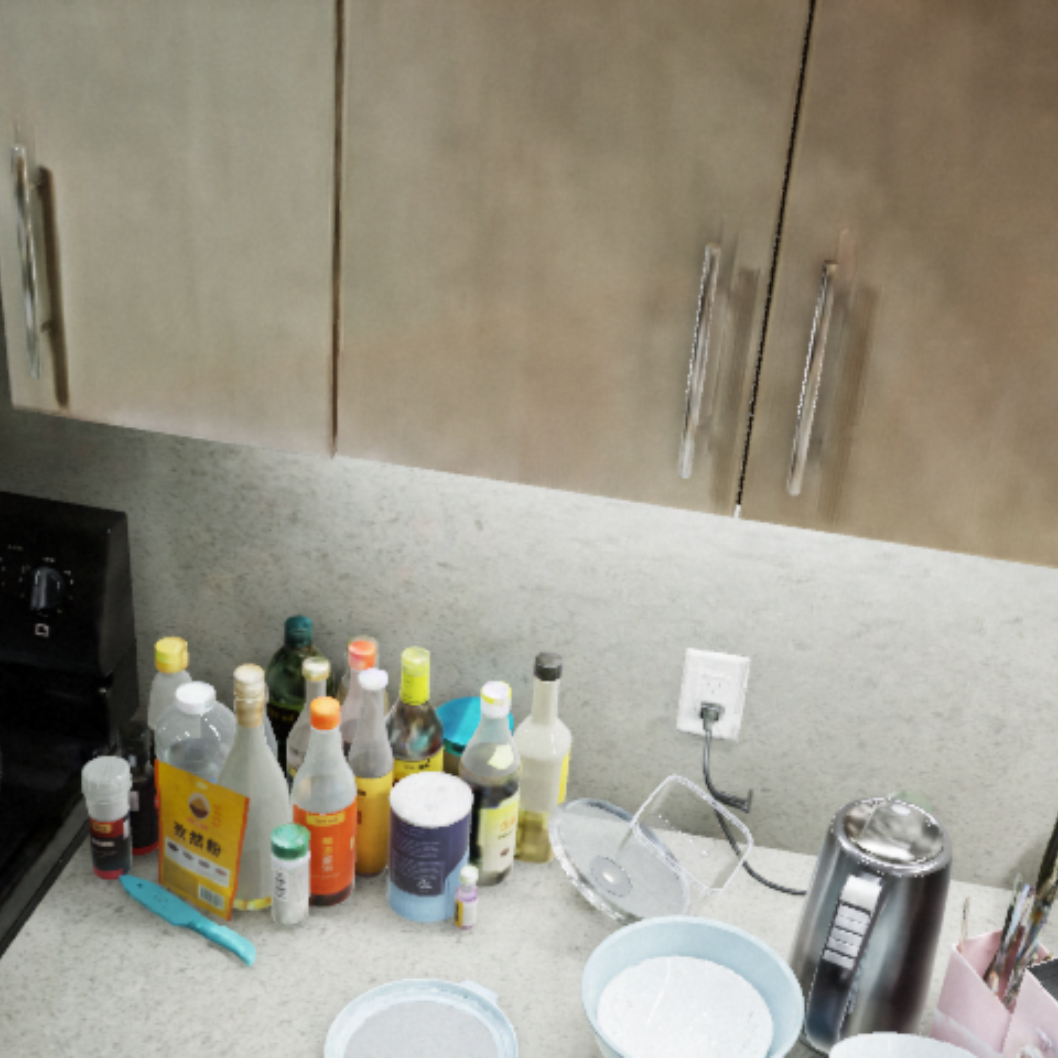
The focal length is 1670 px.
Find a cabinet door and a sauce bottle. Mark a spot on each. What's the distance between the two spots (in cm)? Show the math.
Cabinet door: pixel (1015, 408), depth ≈ 138.2 cm
Sauce bottle: pixel (314, 790), depth ≈ 175.0 cm
Difference across the image ≈ 75.3 cm
Depth difference = 175.0 − 138.2 = 36.8 cm
Total distance = √(difference across the image² + depth difference²) = √(75.3² + 36.8²) = 83.8 cm
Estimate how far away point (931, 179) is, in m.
1.301
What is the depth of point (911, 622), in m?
1.820
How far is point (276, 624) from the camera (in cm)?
193.7
